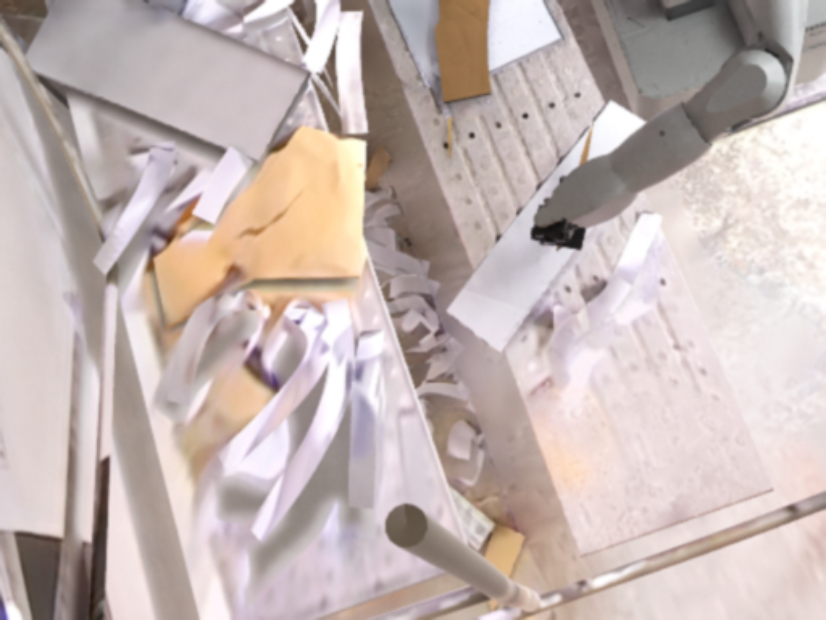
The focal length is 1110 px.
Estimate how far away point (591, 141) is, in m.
2.37
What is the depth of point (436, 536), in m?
1.07
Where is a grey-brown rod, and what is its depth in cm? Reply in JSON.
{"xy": [405, 522], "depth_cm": 102.9}
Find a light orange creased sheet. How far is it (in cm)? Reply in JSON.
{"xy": [304, 242], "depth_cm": 197.9}
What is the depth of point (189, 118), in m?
2.08
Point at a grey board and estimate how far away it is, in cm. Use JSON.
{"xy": [144, 37], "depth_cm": 214.6}
